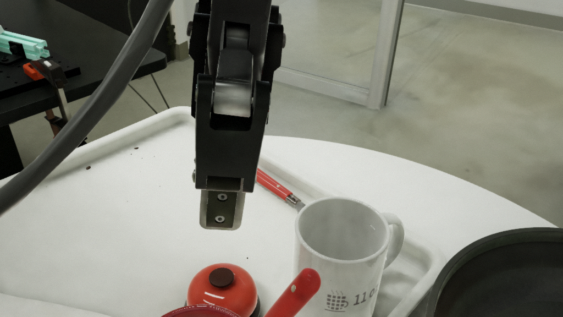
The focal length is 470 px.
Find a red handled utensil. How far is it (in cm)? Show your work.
Position in the image: (296, 298)
Opposite edges: (285, 289), (304, 305)
Size in pixels = sqrt((304 - 285)**2 + (305 - 289)**2) = 25 px
Physical size ~ 1.6 cm
Distance from the camera = focal length * physical size / size in pixels = 470 * 1.6 / 25 = 30.1 cm
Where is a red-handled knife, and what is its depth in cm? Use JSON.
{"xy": [285, 194], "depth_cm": 56.5}
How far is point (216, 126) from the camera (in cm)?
16.6
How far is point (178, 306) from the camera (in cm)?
44.3
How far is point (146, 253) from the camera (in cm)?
49.5
